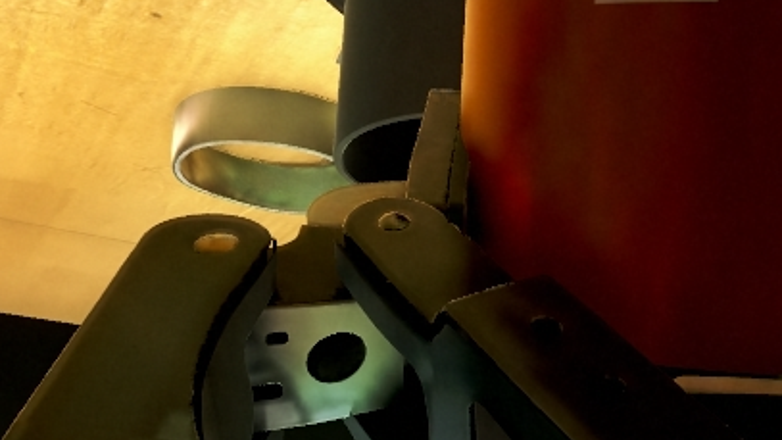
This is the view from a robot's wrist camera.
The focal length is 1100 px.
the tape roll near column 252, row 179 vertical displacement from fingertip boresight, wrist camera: Down 14.6cm.
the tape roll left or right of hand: Left.
